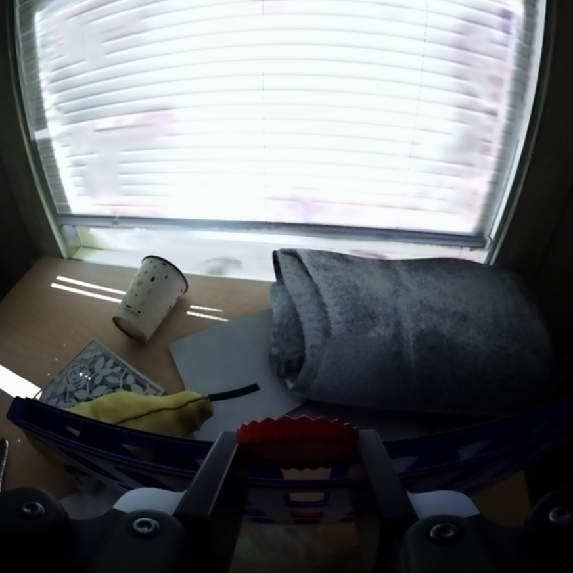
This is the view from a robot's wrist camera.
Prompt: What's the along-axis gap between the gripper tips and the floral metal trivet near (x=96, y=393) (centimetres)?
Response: 22.2

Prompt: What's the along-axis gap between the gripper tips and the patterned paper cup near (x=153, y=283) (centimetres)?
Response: 32.6

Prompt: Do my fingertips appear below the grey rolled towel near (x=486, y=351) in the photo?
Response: yes

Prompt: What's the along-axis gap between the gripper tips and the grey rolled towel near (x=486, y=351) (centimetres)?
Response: 23.7

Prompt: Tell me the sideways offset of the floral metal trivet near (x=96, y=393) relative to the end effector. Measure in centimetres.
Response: left: 24.3

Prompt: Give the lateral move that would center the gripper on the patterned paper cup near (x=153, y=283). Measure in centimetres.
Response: left: 20.9

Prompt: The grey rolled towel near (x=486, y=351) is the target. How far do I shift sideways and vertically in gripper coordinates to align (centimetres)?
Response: right: 21.2; down: 3.8

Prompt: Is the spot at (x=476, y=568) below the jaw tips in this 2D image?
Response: yes

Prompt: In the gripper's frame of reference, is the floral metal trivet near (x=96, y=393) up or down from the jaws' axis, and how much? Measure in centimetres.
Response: down: 9.2

